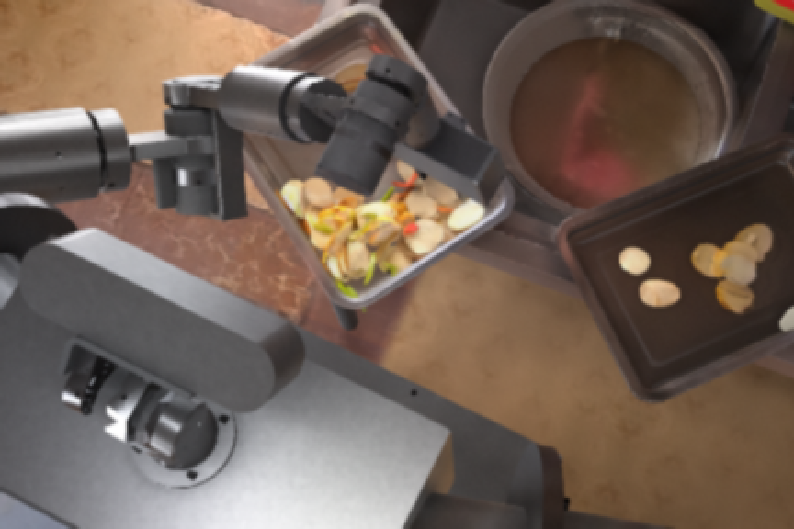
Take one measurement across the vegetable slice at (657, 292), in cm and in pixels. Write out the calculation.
Real size ≈ 4.9 cm
Opposite edges: (639, 292), (679, 292)
Size in pixels = 679 - 639 = 40 px
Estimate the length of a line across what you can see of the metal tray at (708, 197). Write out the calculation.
Real size ≈ 24.9 cm
Opposite edges: (683, 171), (764, 356)
Size in pixels = √((764 - 683)² + (356 - 171)²) = 202 px
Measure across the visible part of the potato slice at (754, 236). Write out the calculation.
Real size ≈ 4.4 cm
Opposite edges: (744, 227), (771, 251)
Size in pixels = √((771 - 744)² + (251 - 227)²) = 36 px
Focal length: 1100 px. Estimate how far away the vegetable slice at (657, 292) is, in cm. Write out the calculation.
Distance from the camera = focal length × real size / size in pixels = 1100 × 4.9 / 40 = 134.8 cm
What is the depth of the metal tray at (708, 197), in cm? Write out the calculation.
Distance from the camera = focal length × real size / size in pixels = 1100 × 24.9 / 202 = 135.6 cm
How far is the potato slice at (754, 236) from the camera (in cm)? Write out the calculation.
Distance from the camera = focal length × real size / size in pixels = 1100 × 4.4 / 36 = 134.4 cm
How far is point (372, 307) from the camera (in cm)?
222.6
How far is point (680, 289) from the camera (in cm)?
134.5
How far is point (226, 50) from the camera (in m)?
2.399
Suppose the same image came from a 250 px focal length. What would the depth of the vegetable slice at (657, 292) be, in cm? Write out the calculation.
Distance from the camera = focal length × real size / size in pixels = 250 × 4.9 / 40 = 30.6 cm
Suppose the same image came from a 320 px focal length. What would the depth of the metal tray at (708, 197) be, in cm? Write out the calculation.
Distance from the camera = focal length × real size / size in pixels = 320 × 24.9 / 202 = 39.4 cm
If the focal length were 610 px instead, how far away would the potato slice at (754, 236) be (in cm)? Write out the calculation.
Distance from the camera = focal length × real size / size in pixels = 610 × 4.4 / 36 = 74.6 cm
